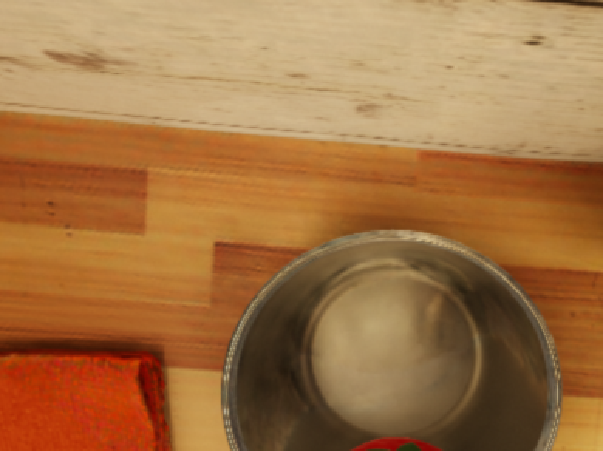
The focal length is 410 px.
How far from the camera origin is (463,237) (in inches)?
6.72

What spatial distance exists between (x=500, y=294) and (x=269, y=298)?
8.4 cm

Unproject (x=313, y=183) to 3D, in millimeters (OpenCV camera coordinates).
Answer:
(8, -18, 187)

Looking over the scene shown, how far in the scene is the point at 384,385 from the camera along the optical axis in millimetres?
177

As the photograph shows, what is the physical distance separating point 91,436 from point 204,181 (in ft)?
0.398

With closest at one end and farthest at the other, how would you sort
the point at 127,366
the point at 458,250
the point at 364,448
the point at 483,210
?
the point at 364,448 < the point at 458,250 < the point at 483,210 < the point at 127,366

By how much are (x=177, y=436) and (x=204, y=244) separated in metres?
0.089

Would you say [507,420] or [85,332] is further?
[85,332]

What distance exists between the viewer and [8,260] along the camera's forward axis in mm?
218

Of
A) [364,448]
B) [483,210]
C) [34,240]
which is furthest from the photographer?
[34,240]

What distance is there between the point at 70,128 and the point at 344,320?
0.474ft

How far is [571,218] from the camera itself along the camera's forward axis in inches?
6.27

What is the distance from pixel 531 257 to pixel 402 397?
3.43 inches

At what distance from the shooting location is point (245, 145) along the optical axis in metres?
0.194

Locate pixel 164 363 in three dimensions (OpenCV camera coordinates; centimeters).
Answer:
(-5.7, 6.4, 20.1)

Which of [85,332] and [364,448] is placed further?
[85,332]

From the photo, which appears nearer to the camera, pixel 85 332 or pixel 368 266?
pixel 368 266

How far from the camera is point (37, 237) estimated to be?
21.5 centimetres

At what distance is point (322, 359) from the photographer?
0.184 metres

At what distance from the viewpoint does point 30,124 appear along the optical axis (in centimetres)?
21.6

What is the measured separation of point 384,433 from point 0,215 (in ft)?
0.639

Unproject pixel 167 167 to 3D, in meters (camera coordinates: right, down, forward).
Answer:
(-0.053, -0.024, 0.202)

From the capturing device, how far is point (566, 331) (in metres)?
0.158
